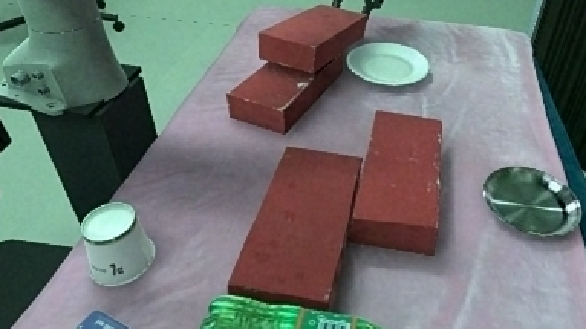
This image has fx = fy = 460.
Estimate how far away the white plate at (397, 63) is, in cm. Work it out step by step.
Actual size ~ 17.3 cm
Edge pixels: (347, 64), (428, 64)
Size in pixels = 428 - 347 = 81 px
Distance from the camera = focal length * actual size / size in pixels = 460 * 17.3 / 81 = 98.2 cm
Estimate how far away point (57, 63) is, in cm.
77.8
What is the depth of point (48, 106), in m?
0.812
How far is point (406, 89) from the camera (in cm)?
94.1
